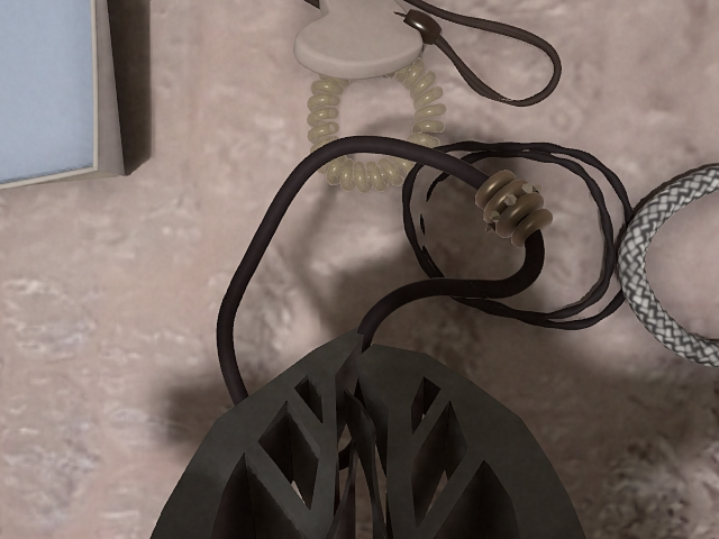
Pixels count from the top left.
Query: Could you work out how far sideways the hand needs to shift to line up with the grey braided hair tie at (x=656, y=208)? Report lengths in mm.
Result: right by 79
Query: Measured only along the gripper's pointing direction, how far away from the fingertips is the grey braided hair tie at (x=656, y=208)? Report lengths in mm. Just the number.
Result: 72
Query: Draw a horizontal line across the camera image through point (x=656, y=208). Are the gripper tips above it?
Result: no
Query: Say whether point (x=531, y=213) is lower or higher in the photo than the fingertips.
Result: higher
